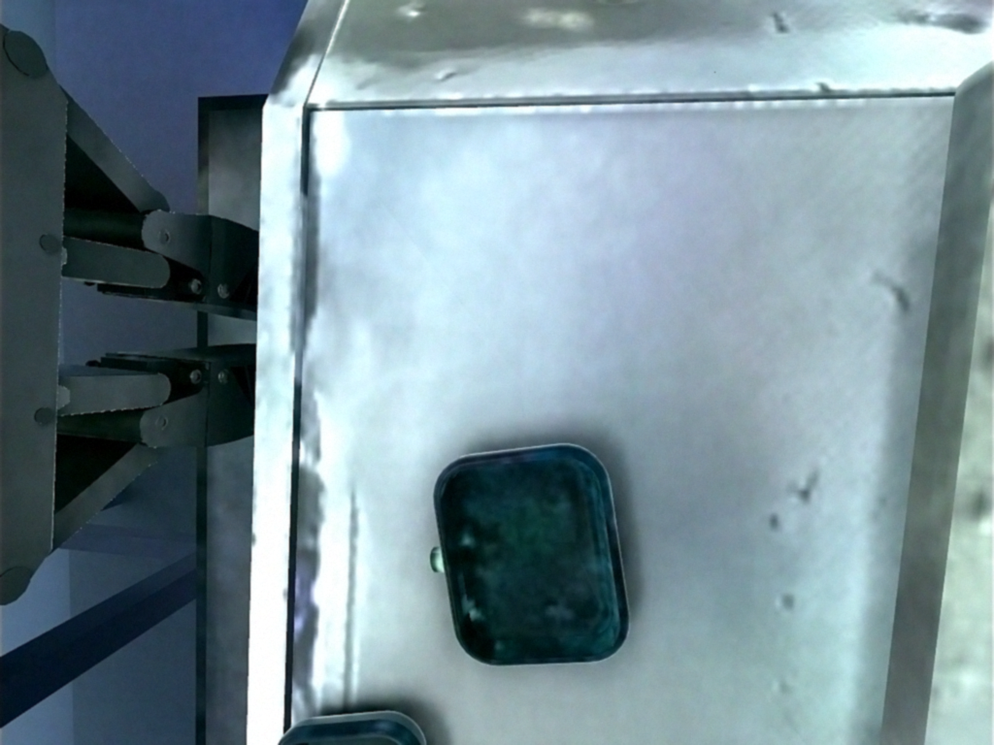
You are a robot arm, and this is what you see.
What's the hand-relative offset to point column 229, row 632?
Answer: Move 64 mm left, 155 mm down and 52 mm forward.
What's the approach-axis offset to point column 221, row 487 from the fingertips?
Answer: About 53 mm along the axis.
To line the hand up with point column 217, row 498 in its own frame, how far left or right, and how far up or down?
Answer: To center point column 217, row 498 on the tool axis, the gripper moves 68 mm left and 83 mm down.
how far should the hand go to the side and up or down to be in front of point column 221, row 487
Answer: That's 66 mm left and 77 mm down.
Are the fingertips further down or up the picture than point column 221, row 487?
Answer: The fingertips are further up in the picture.
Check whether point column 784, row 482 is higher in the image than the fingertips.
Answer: No.
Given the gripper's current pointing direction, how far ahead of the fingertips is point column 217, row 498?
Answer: Looks like 53 mm.
